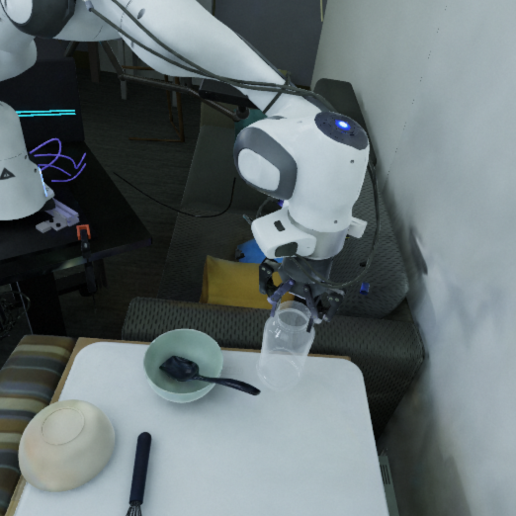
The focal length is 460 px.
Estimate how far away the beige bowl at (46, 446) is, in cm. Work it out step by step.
True size: about 13.9 cm
Edge pixels: (34, 416), (94, 476)
Size in pixels = sqrt((94 - 34)^2 + (476 - 416)^2) = 85 px
Depth = focal length * true size / size in pixels = 460 * 13.9 / 85 = 75.2 cm
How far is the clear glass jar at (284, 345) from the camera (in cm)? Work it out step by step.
True size: about 8.1 cm
Edge pixels: (263, 339), (308, 352)
Size in pixels = sqrt((308 - 263)^2 + (352 - 339)^2) = 47 px
Depth = focal length * true size / size in pixels = 460 * 8.1 / 47 = 79.3 cm
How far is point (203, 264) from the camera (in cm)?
152.3
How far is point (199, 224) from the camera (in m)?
1.68
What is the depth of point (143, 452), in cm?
78.0
